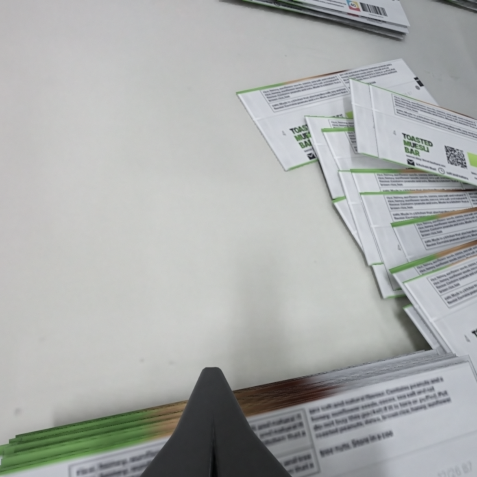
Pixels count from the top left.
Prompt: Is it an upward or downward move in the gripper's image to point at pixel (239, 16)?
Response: up

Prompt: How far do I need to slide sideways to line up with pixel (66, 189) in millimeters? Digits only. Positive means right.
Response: -86

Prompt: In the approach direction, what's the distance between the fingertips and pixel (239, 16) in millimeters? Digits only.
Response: 317

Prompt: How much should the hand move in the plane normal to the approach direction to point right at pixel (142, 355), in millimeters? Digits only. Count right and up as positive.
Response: -37, -55

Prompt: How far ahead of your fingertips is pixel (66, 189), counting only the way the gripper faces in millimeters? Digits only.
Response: 140

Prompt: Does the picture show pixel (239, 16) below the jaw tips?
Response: no

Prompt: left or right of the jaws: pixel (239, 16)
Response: right

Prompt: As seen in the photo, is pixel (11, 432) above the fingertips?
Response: no

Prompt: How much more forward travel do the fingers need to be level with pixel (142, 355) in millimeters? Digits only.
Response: 74

